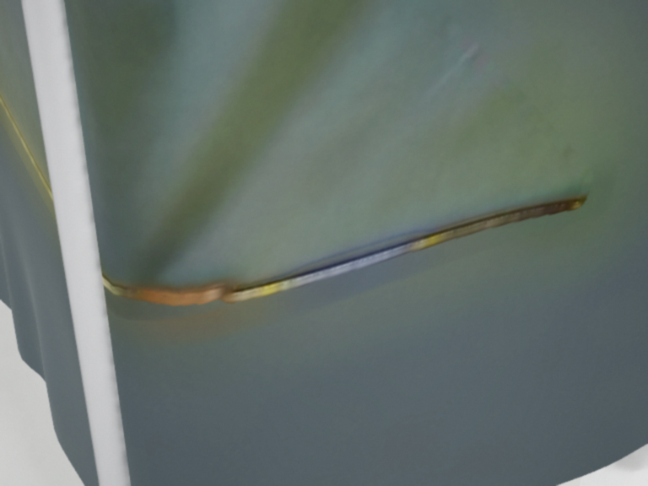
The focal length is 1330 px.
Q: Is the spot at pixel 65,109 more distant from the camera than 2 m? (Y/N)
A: N
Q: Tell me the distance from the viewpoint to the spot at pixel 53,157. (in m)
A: About 0.808 m from the camera.
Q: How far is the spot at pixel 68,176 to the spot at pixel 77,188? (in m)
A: Around 0.011 m.
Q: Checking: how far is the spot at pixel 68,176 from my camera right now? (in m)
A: Roughly 0.817 m.
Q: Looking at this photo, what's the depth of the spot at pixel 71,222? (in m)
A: Estimated at 0.840 m.
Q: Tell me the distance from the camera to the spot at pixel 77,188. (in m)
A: Maybe 0.825 m.
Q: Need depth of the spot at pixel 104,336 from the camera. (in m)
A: The camera is 0.911 m from the spot at pixel 104,336.
